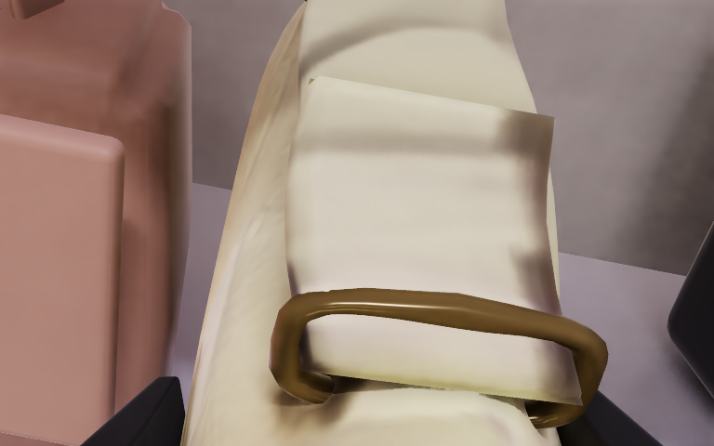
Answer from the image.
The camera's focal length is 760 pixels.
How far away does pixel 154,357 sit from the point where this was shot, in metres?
0.195 m
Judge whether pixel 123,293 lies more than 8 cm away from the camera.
Yes
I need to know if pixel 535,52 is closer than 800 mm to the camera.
Yes
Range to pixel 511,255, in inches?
2.8 in
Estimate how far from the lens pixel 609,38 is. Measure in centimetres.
36.2 cm
